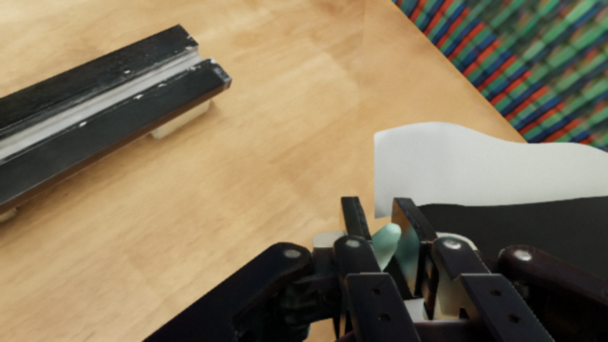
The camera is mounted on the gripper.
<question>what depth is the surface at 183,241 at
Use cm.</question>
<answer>From where the picture was taken, the surface at 183,241 is about 33.4 cm away.</answer>
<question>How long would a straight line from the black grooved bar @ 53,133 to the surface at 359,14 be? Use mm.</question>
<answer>Taking depth into account, the black grooved bar @ 53,133 and the surface at 359,14 are 382 mm apart.</answer>
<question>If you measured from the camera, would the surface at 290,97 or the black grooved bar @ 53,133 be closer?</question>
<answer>Between the surface at 290,97 and the black grooved bar @ 53,133, the one that comes first in depth is the black grooved bar @ 53,133.</answer>
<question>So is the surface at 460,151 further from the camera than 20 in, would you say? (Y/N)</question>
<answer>N</answer>
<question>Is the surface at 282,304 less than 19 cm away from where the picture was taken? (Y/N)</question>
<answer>Y</answer>
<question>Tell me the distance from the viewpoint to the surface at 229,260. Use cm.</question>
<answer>Looking through the camera, the surface at 229,260 is about 33.9 cm away.</answer>
